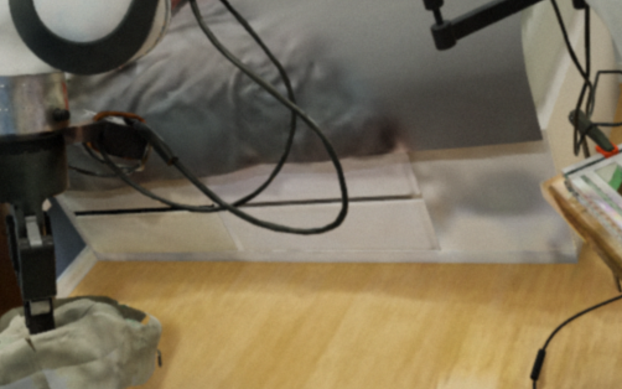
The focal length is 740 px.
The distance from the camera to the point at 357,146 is 2.14 meters.
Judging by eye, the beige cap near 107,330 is 0.61 meters from the camera.
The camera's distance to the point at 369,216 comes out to 2.33 meters.
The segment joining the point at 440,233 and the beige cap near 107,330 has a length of 1.74 meters.
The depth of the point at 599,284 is 2.00 meters.
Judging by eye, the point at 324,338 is 2.23 meters from the camera.
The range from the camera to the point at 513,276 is 2.15 meters.
